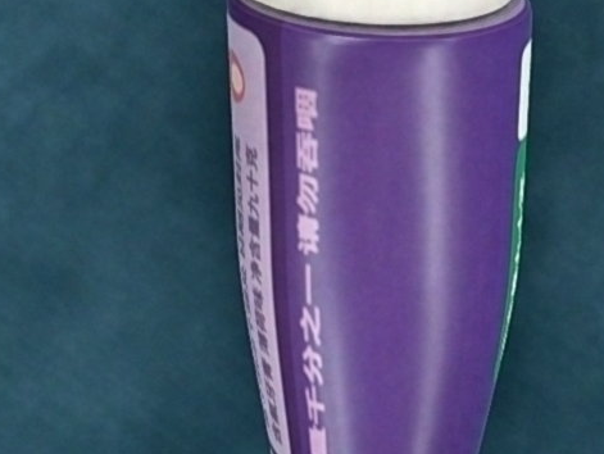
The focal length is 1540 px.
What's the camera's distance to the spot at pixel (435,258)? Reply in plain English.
The spot at pixel (435,258) sits about 16.6 cm away.
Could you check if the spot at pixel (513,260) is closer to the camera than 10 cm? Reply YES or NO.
NO.
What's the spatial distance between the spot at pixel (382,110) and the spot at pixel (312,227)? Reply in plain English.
That's roughly 1.6 cm.
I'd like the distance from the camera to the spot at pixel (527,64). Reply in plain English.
Roughly 16.6 cm.
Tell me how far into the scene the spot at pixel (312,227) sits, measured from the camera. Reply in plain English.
Roughly 16.5 cm.
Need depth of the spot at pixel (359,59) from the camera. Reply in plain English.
The camera is 15.4 cm from the spot at pixel (359,59).
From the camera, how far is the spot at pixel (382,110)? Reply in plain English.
Depth: 15.7 cm.
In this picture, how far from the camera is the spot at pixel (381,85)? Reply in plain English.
The spot at pixel (381,85) sits about 15.5 cm away.
